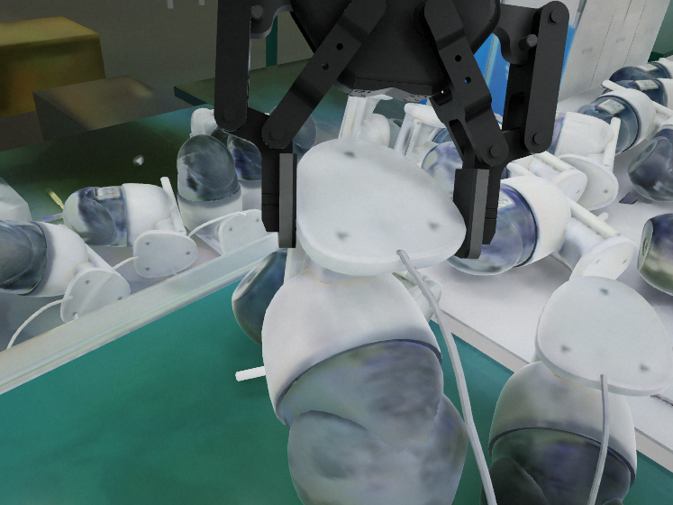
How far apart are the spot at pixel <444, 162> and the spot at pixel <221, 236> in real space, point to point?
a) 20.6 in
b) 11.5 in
b
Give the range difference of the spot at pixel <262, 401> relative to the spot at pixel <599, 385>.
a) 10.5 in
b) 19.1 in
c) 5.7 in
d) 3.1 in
c
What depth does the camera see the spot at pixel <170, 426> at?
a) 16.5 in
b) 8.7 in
a
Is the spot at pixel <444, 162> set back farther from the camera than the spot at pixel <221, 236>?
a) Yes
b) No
b
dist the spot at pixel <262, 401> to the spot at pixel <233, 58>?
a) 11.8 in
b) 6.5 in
a
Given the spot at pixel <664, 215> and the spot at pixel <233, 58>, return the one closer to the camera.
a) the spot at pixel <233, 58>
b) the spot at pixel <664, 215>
a
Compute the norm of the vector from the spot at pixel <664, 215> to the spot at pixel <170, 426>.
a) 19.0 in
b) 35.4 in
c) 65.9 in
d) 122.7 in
a
